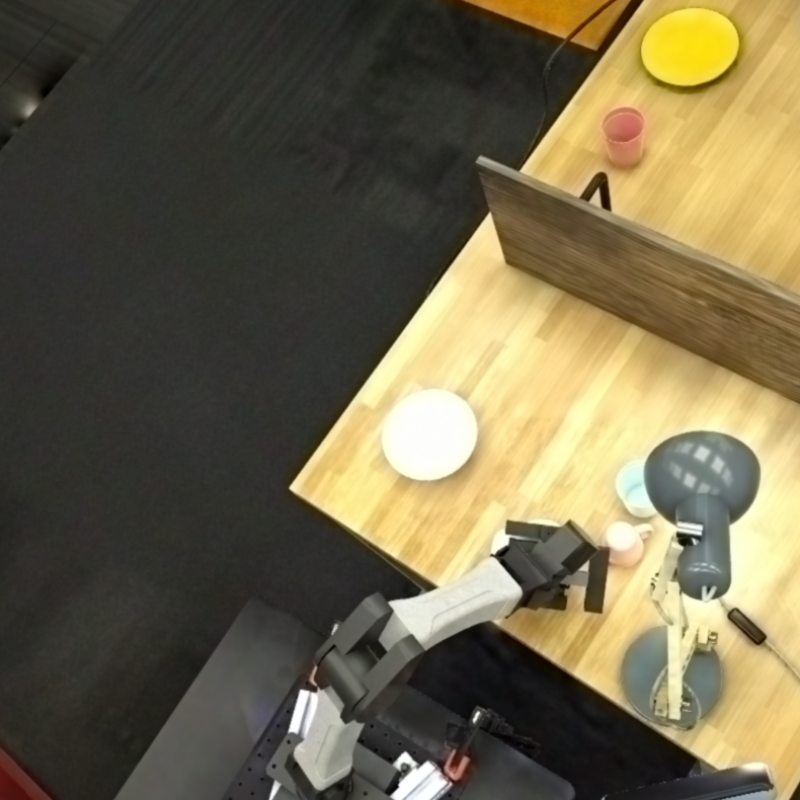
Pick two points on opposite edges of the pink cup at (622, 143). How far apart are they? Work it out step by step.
Physical size ≈ 10.1 cm
Edges: (622, 106), (622, 167)
Apparent size = 167 - 106 = 61 px
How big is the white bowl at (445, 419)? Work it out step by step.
Physical size ≈ 15.6 cm
Edges: (386, 456), (472, 413)
Apparent size = √((472 - 386)² + (456 - 413)²) = 96 px
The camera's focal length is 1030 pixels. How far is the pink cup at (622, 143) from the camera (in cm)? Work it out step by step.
Depth = focal length × physical size / apparent size = 1030 × 10.1 / 61 = 170.5 cm
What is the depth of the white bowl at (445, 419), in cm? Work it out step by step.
Depth = focal length × physical size / apparent size = 1030 × 15.6 / 96 = 167.4 cm
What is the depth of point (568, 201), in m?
1.478
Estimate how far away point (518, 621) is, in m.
1.578
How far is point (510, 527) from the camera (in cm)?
149.3
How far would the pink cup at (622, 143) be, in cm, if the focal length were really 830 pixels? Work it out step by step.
Depth = focal length × physical size / apparent size = 830 × 10.1 / 61 = 137.4 cm
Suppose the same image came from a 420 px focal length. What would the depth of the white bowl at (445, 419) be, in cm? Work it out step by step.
Depth = focal length × physical size / apparent size = 420 × 15.6 / 96 = 68.2 cm
